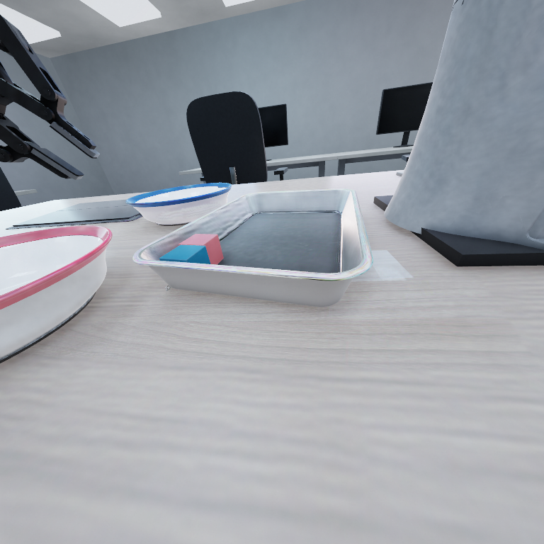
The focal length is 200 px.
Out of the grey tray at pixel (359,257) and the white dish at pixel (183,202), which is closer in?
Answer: The grey tray.
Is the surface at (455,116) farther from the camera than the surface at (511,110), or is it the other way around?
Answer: The surface at (455,116).
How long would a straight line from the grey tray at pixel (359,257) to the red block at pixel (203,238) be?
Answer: Approximately 10.4 centimetres.
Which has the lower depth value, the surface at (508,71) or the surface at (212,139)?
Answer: The surface at (508,71).
